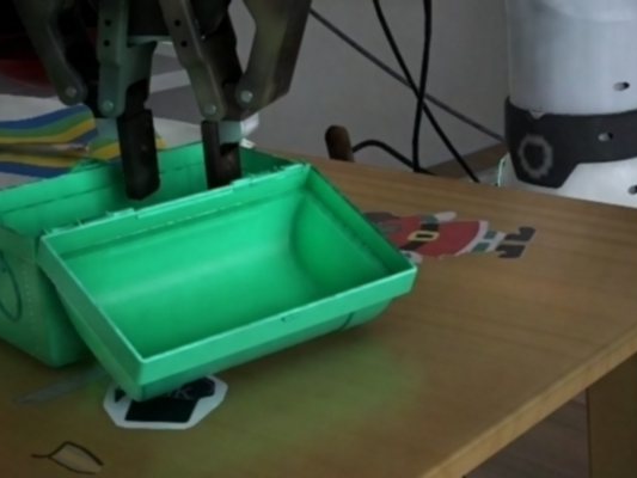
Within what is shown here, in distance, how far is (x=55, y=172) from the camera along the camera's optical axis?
0.874 meters

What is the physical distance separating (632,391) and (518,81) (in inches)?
16.81

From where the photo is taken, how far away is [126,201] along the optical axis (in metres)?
0.691

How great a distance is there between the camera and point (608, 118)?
3.505ft

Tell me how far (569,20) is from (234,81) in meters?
0.472

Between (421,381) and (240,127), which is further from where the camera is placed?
(240,127)

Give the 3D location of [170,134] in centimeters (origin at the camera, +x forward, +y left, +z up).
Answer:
(93.9, 9.3, 6.6)

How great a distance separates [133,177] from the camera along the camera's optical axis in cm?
66.4

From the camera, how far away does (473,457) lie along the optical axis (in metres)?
0.530

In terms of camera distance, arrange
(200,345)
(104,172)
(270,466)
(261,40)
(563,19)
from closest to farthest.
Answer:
1. (270,466)
2. (200,345)
3. (261,40)
4. (104,172)
5. (563,19)

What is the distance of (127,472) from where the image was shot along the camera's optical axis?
51.9 cm

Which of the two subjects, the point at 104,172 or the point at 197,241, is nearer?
the point at 197,241

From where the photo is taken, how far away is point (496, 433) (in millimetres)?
540

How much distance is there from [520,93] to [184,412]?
0.598 metres

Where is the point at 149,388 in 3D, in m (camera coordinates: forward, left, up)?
(0.558, 0.063, -0.056)

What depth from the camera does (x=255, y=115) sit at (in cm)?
64.6

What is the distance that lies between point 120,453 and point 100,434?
0.062 ft
